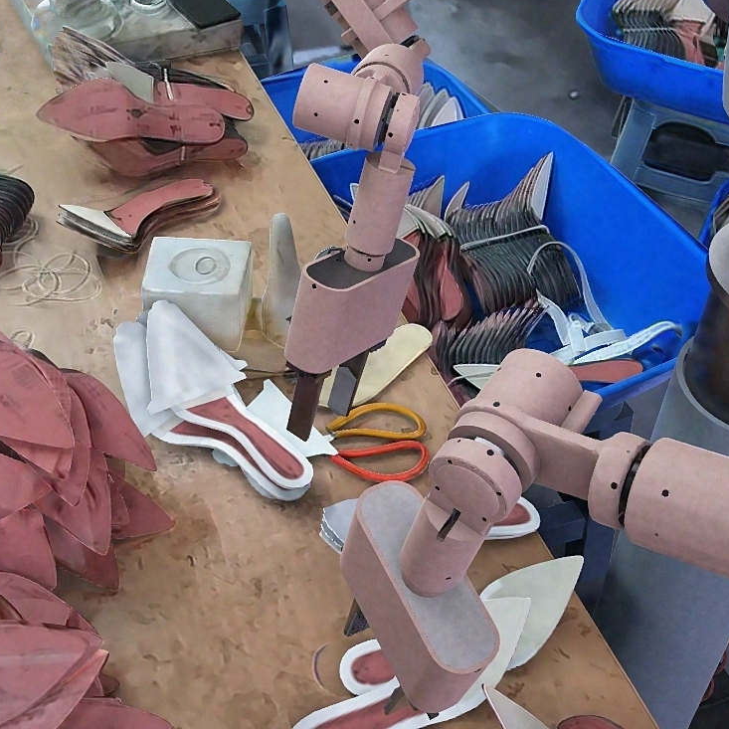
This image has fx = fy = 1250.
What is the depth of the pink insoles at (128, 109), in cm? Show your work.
Physical size ≈ 26.8 cm
Endpoints: (59, 88), (248, 147)
Apparent size = sqrt((248 - 59)^2 + (147 - 88)^2) = 198 px
Distance = focal length * physical size / apparent size = 1250 * 26.8 / 198 = 169.2 cm
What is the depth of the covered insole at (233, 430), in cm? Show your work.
Physical size ≈ 22.5 cm
Endpoints: (147, 344), (292, 489)
Apparent size = sqrt((292 - 147)^2 + (489 - 344)^2) = 205 px
Distance = focal length * physical size / apparent size = 1250 * 22.5 / 205 = 137.2 cm
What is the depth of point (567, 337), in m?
1.848
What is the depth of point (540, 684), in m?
1.175
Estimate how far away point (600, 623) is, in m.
1.660
